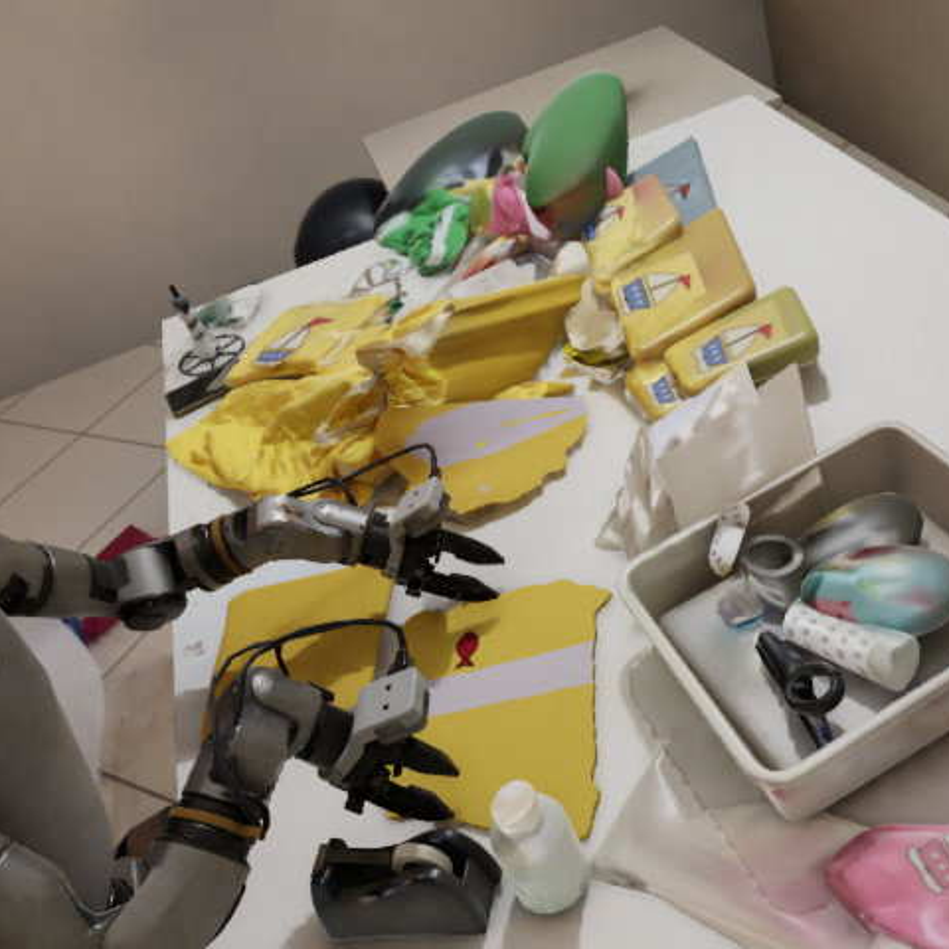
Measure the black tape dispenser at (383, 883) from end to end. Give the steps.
True span ≈ 14.8 cm
Edges: (310, 886), (501, 880)
Apparent span = √((501 − 310)² + (886 − 880)²) = 191 px
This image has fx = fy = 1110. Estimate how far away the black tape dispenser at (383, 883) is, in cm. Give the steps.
Depth = focal length × true span ÷ apparent span = 1110 × 14.8 ÷ 191 = 86.0 cm
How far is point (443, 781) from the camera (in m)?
0.99
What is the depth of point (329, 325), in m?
1.60
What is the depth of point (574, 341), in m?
1.46
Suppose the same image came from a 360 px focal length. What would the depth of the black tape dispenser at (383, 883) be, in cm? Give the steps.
Depth = focal length × true span ÷ apparent span = 360 × 14.8 ÷ 191 = 27.9 cm
